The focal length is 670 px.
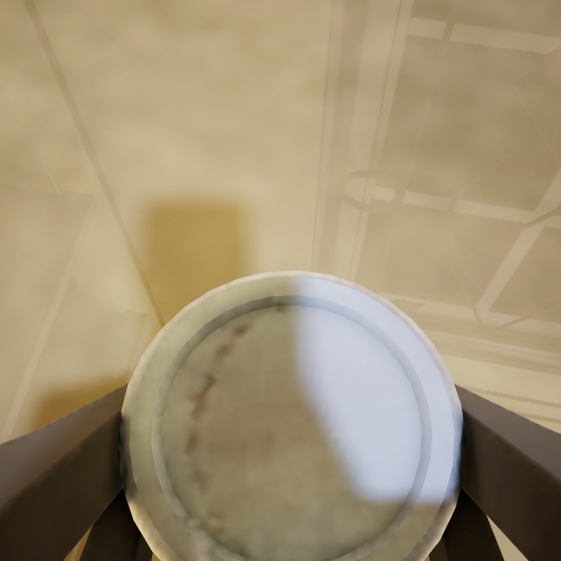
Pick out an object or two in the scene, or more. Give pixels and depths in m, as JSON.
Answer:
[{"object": "grey cylinder", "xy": [351, 444], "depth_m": 0.076}]

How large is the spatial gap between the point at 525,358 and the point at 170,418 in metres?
0.115

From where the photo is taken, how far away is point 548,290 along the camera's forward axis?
174 millimetres

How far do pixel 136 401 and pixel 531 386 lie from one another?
0.381 ft

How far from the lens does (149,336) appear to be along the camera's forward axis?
0.169 meters

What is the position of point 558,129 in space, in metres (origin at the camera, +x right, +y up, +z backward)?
(0.082, 0.045, -0.198)

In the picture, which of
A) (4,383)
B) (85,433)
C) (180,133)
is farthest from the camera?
(180,133)

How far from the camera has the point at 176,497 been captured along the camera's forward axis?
2.92 inches

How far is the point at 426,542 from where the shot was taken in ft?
0.236

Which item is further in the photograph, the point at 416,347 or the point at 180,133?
the point at 180,133

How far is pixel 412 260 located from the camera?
17.9 centimetres

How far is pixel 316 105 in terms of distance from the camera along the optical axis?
20.3 cm

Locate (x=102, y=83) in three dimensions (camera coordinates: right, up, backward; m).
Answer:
(-0.055, 0.061, -0.207)

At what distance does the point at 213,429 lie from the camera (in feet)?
0.252

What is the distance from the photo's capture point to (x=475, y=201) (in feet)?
0.613

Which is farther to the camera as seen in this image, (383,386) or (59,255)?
(59,255)

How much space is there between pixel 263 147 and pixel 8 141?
7.6 cm

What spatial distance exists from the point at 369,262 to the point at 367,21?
90mm
